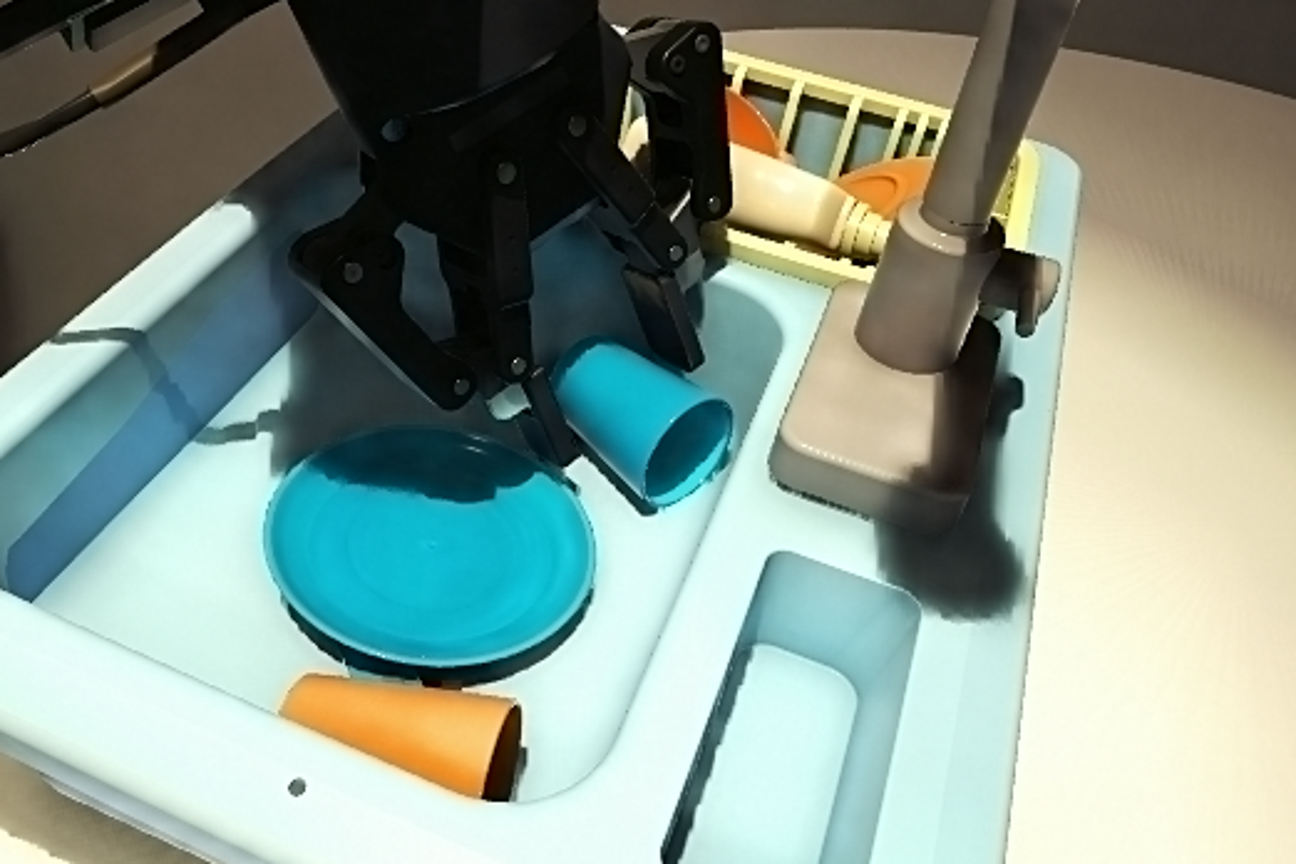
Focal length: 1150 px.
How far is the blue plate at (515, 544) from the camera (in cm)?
34.3
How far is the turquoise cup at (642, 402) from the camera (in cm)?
37.3
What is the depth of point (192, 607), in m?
0.328
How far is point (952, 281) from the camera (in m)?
0.297
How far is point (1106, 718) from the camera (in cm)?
37.8
